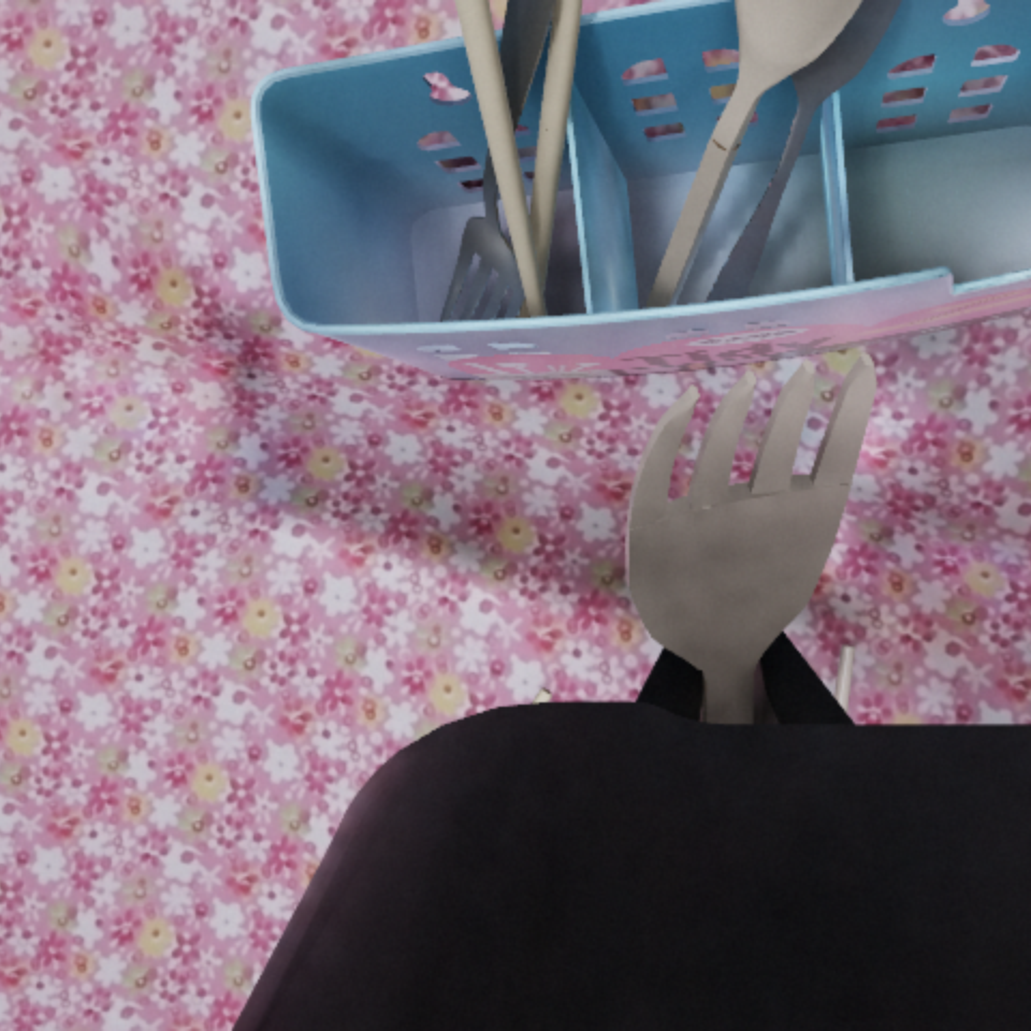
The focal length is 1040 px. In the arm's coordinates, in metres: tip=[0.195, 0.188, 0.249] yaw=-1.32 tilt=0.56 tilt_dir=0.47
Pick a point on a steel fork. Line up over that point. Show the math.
Steel fork: at (495, 248)
Going straight down, the gripper lands at: (758, 539)
Offset right in the picture ≈ -0.075 m
Offset up in the picture ≈ 0.086 m
Picture right, in the arm's axes = (cos(yaw), sin(yaw)) = (cos(-1.32), sin(-1.32)) = (0.248, -0.969)
Picture up, in the arm's axes = (-sin(yaw), cos(yaw)) = (0.969, 0.248)
Move = offset right × picture right + offset up × picture up = -0.075 × (0.248, -0.969) + 0.086 × (0.969, 0.248) = (0.065, 0.094) m
Target = tip + move = (0.195, 0.188) + (0.065, 0.094) = (0.260, 0.282) m
Length of the move = √(0.065² + 0.094²) = 0.114 m
Lined up before moving (within 0.02 m)? 0.114 ≥ 0.02, so no
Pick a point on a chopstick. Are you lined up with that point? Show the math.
Chopstick: at (559, 65)
Going straight down, the gripper lands at: (758, 539)
Offset right in the picture ≈ -0.040 m
Offset up in the picture ≈ 0.113 m
Picture right, in the arm's axes = (cos(yaw), sin(yaw)) = (cos(-1.32), sin(-1.32)) = (0.248, -0.969)
Picture up, in the arm's axes = (-sin(yaw), cos(yaw)) = (0.969, 0.248)
Move = offset right × picture right + offset up × picture up = -0.040 × (0.248, -0.969) + 0.113 × (0.969, 0.248) = (0.100, 0.067) m
Target = tip + move = (0.195, 0.188) + (0.100, 0.067) = (0.295, 0.255) m
Length of the move = √(0.100² + 0.067²) = 0.120 m
Lined up (within 0.02 m)? 0.120 ≥ 0.02, so no
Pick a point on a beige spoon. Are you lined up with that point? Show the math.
Beige spoon: at (797, 33)
Going straight down, the gripper lands at: (758, 539)
Offset right in the picture ≈ 0.011 m
Offset up in the picture ≈ 0.116 m
Picture right, in the arm's axes = (cos(yaw), sin(yaw)) = (cos(-1.32), sin(-1.32)) = (0.248, -0.969)
Picture up, in the arm's axes = (-sin(yaw), cos(yaw)) = (0.969, 0.248)
Move = offset right × picture right + offset up × picture up = 0.011 × (0.248, -0.969) + 0.116 × (0.969, 0.248) = (0.115, 0.018) m
Target = tip + move = (0.195, 0.188) + (0.115, 0.018) = (0.310, 0.206) m
Length of the move = √(0.115² + 0.018²) = 0.116 m
Lined up (within 0.02 m)? 0.116 ≥ 0.02, so no
